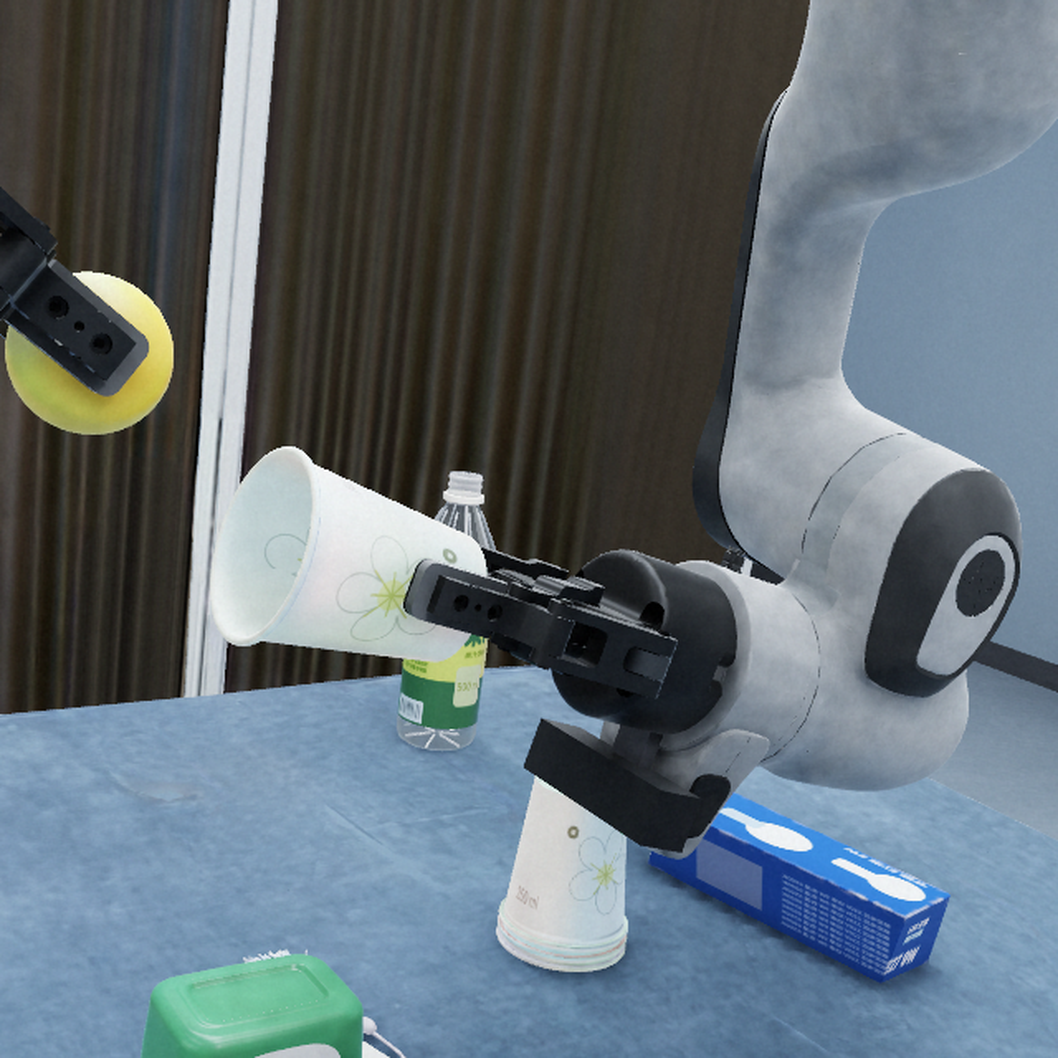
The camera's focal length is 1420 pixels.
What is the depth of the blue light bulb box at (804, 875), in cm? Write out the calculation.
True span ≈ 6.8 cm
Edges: (777, 930), (825, 835)
Span in pixels = √((825 - 777)² + (930 - 835)²) = 106 px
Distance = focal length × true span / span in pixels = 1420 × 6.8 / 106 = 91.1 cm
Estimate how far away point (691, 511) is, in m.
1.614
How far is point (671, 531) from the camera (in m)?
1.612
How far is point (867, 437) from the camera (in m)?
0.682
